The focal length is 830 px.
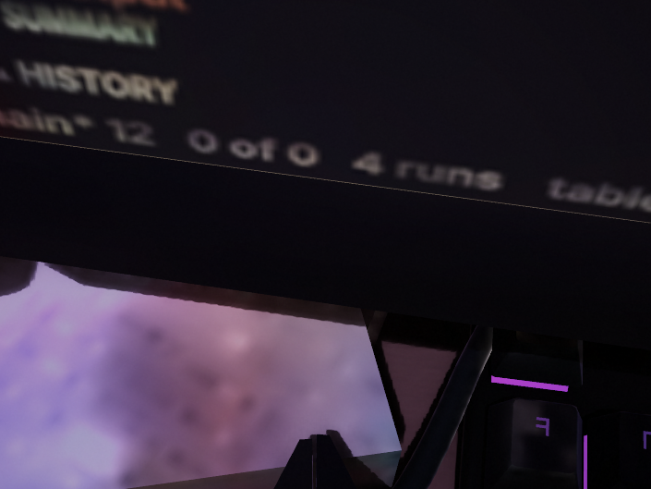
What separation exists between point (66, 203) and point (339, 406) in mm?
60

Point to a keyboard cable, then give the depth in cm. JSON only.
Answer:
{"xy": [413, 485], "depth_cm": 14.2}

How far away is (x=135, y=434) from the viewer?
5.10 inches

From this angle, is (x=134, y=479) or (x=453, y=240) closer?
(x=453, y=240)

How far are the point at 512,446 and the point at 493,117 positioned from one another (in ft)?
0.305

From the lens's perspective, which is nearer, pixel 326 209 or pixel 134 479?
pixel 326 209

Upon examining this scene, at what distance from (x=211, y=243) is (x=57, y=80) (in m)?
0.025

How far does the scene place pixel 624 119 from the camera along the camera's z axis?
0.071 m

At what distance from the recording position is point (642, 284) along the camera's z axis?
8.7 cm

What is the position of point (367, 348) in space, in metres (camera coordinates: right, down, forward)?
(0.007, 0.017, 0.139)

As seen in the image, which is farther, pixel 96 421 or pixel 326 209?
pixel 96 421

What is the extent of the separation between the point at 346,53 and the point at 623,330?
4.7cm

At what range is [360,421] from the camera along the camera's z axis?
13.2cm

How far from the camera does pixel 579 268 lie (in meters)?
0.087

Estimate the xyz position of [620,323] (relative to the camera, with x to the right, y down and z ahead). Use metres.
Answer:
(0.033, 0.009, 0.093)

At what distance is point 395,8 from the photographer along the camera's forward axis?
66 mm

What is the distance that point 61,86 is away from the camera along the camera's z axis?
78mm

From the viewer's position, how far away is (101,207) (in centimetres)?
9.1
